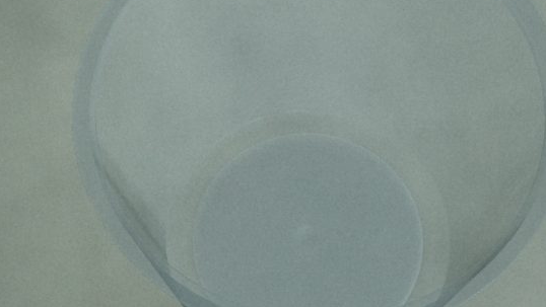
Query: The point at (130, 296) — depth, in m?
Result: roughly 0.190 m
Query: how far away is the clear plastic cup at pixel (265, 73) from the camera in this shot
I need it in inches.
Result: roughly 7.4 in
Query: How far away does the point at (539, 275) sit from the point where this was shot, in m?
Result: roughly 0.191 m
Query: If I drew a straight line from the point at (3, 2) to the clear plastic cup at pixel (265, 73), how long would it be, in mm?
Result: roughly 68 mm
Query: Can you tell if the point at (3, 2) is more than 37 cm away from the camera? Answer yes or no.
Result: no
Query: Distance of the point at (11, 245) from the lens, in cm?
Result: roughly 19.4 cm
